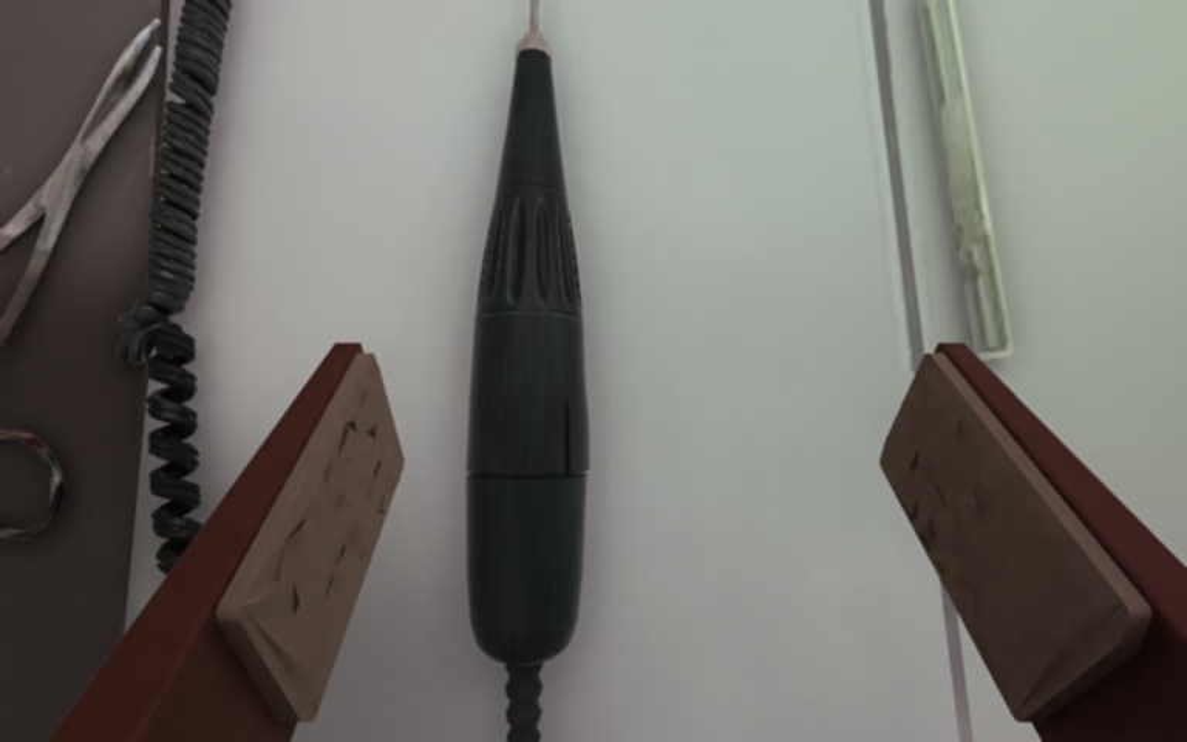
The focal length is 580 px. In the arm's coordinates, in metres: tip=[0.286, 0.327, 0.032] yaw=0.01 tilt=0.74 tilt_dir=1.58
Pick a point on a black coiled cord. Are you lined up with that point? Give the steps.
Black coiled cord: at (175, 214)
Spot straight below the gripper: (621, 415)
Offset right in the picture ≈ -0.115 m
Offset up in the picture ≈ 0.051 m
Picture right, in the arm's axes = (cos(yaw), sin(yaw)) = (cos(0.01), sin(0.01)) = (1.000, 0.010)
Picture up, in the arm's axes = (-sin(yaw), cos(yaw)) = (-0.010, 1.000)
Move = offset right * picture right + offset up * picture up = -0.115 * (1.000, 0.010) + 0.051 * (-0.010, 1.000) = (-0.116, 0.050) m
Goal = tip + move = (0.286, 0.327) + (-0.116, 0.050) = (0.170, 0.377) m
Distance to move = sqrt((-0.116)^2 + 0.050^2) = 0.126 m
Lined up (within 0.02 m)? 0.126 >= 0.02, so no
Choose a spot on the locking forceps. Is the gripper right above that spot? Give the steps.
Locking forceps: at (101, 125)
Spot straight below the gripper: (621, 415)
Offset right in the picture ≈ -0.138 m
Offset up in the picture ≈ 0.076 m
Picture right, in the arm's axes = (cos(yaw), sin(yaw)) = (cos(0.01), sin(0.01)) = (1.000, 0.010)
Picture up, in the arm's axes = (-sin(yaw), cos(yaw)) = (-0.010, 1.000)
Move = offset right * picture right + offset up * picture up = -0.138 * (1.000, 0.010) + 0.076 * (-0.010, 1.000) = (-0.139, 0.075) m
Goal = tip + move = (0.286, 0.327) + (-0.139, 0.075) = (0.147, 0.402) m
Distance to move = sqrt((-0.139)^2 + 0.075^2) = 0.158 m
Lined up (within 0.02 m)? 0.158 >= 0.02, so no
